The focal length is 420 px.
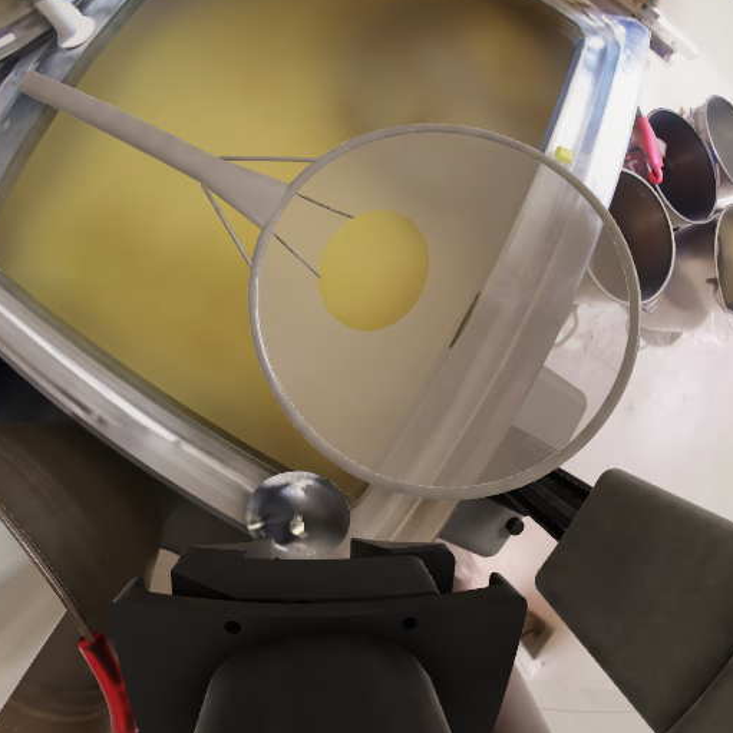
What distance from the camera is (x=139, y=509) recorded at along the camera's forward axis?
1.111 feet

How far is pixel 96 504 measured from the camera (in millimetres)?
264

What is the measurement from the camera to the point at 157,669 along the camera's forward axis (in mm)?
78

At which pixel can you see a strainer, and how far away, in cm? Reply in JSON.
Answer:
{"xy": [567, 379], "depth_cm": 25.2}

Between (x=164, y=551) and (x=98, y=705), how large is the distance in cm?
35.5

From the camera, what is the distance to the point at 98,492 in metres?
0.28

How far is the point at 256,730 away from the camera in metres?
0.05

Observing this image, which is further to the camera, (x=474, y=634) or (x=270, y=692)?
(x=474, y=634)

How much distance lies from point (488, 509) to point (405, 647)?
927 mm

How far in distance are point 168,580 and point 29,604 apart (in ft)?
1.18

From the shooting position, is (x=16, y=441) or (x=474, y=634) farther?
(x=16, y=441)

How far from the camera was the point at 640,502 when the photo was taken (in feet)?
1.16

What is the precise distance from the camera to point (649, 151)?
1.725ft

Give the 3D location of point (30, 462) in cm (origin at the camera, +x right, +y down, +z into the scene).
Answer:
(-22.7, 7.6, 22.2)

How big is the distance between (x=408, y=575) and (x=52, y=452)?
300mm

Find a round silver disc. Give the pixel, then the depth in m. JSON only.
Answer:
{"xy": [304, 518], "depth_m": 0.300}

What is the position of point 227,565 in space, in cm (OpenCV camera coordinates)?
(-3.6, 5.6, 10.4)

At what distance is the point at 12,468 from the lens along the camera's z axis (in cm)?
19.8

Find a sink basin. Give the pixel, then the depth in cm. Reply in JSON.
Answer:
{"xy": [81, 69], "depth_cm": 24.9}
